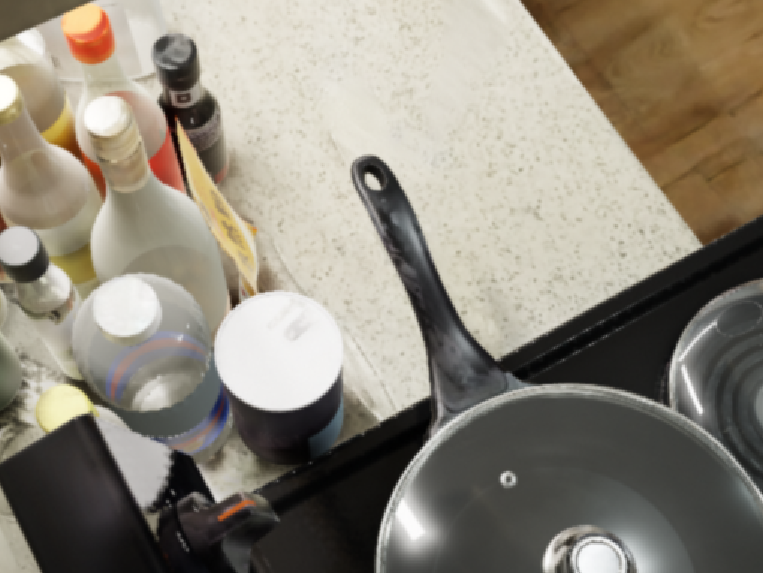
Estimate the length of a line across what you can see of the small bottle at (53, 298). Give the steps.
True span: about 3.8 cm
Edges: (27, 316), (73, 285)
Apparent span = sqrt((73 - 27)^2 + (316 - 285)^2) = 55 px
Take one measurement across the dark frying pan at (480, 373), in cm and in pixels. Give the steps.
True span: about 19.1 cm
Edges: (353, 162), (477, 405)
Apparent span = sqrt((477 - 353)^2 + (405 - 162)^2) = 273 px
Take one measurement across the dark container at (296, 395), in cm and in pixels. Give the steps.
True span: about 8.2 cm
Edges: (221, 378), (342, 378)
Apparent span = 342 - 221 = 121 px
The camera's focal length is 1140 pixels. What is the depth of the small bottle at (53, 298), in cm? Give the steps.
Distance = focal length * true span / apparent span = 1140 * 3.8 / 55 = 78.8 cm
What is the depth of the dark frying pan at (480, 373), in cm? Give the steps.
Distance = focal length * true span / apparent span = 1140 * 19.1 / 273 = 79.8 cm
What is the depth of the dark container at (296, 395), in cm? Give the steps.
Distance = focal length * true span / apparent span = 1140 * 8.2 / 121 = 77.3 cm
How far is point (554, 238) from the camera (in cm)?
95.5
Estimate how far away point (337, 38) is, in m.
1.018
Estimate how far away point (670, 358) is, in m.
0.865
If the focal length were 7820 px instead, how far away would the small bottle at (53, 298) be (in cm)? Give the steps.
Distance = focal length * true span / apparent span = 7820 * 3.8 / 55 = 540.3 cm
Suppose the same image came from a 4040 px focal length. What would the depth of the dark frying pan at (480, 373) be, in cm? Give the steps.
Distance = focal length * true span / apparent span = 4040 * 19.1 / 273 = 282.7 cm
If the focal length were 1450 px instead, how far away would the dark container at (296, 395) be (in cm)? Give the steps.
Distance = focal length * true span / apparent span = 1450 * 8.2 / 121 = 98.3 cm
